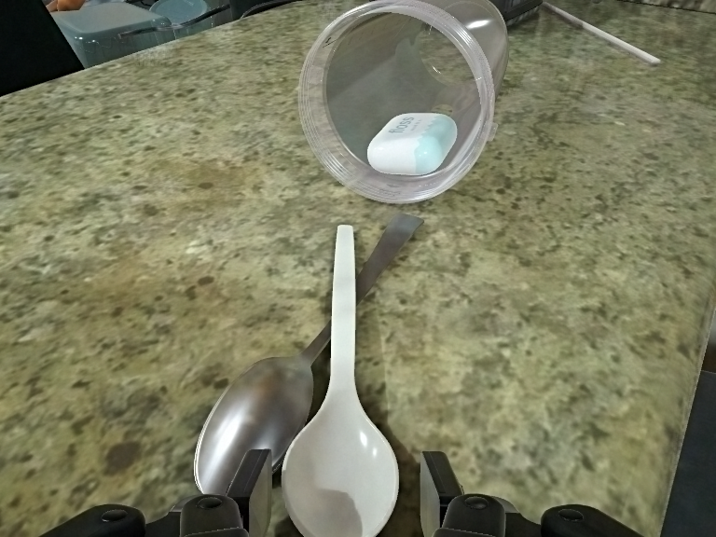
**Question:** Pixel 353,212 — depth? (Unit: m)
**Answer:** Pixel 353,212 is at a depth of 0.303 m.

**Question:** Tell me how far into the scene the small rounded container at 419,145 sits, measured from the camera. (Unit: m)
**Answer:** The small rounded container at 419,145 sits 0.300 m from the camera.

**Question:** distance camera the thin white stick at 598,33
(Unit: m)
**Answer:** Relative to the camera, the thin white stick at 598,33 sits at a depth of 0.555 m.

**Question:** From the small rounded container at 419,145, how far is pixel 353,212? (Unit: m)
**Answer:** The distance of the small rounded container at 419,145 from pixel 353,212 is about 0.051 m.

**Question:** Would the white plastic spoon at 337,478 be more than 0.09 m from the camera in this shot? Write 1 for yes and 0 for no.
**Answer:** 1

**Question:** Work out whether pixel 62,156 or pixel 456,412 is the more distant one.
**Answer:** Between pixel 62,156 and pixel 456,412, the one lying at greater depth is pixel 62,156.

